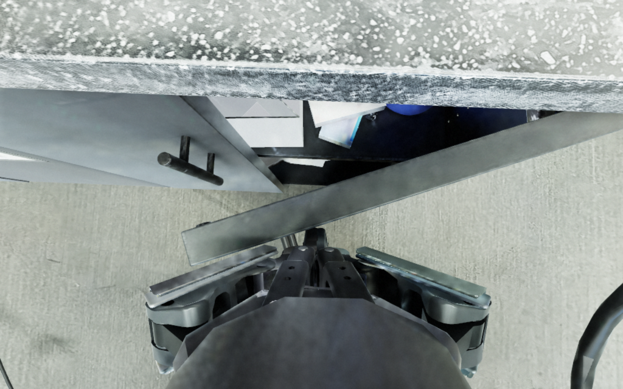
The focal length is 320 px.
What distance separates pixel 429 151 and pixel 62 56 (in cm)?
48.1

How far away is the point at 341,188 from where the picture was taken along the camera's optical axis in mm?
169

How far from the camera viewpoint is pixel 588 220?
981 mm

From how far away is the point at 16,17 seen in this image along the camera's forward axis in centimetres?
13.7

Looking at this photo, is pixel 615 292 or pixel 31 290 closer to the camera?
pixel 615 292

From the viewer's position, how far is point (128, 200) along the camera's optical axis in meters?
0.998

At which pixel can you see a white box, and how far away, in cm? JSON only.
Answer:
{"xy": [337, 133], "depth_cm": 49.7}

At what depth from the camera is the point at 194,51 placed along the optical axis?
0.135 meters

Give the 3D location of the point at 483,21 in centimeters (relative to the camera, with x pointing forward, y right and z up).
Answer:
(13.5, 7.3, 7.3)

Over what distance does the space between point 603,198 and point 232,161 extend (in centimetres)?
115.4

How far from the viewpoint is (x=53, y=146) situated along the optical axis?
386 mm

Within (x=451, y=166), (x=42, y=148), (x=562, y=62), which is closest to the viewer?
(x=562, y=62)

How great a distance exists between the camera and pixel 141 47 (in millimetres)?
135

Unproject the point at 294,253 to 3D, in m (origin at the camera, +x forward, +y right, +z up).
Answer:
(0.152, -0.008, -0.028)

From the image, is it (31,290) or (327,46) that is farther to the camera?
(31,290)

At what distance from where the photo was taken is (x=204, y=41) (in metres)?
0.135

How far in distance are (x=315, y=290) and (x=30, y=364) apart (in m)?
1.292

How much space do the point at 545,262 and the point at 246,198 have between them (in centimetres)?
93.9
